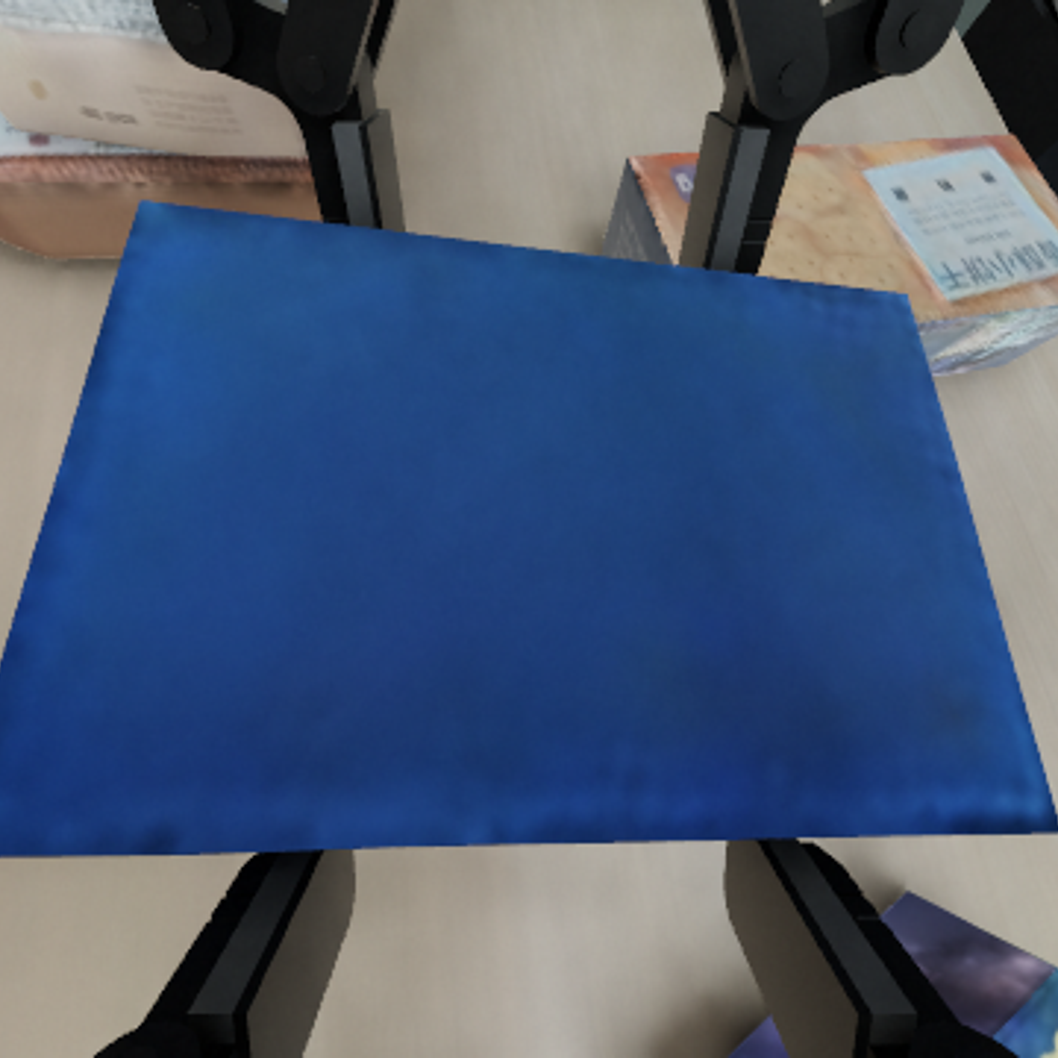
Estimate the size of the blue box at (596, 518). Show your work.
Actual size ≈ 15.5 cm
Endpoints: (41, 530), (969, 510)
Size in pixels = √((969 − 41)² + (530 − 510)²) = 928 px
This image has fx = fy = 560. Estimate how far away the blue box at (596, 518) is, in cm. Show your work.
Depth = focal length × actual size ÷ size in pixels = 560 × 15.5 ÷ 928 = 9.4 cm
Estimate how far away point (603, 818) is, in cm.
7.9
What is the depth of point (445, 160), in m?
0.283
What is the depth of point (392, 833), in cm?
7.5
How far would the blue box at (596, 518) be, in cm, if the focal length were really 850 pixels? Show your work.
Depth = focal length × actual size ÷ size in pixels = 850 × 15.5 ÷ 928 = 14.2 cm
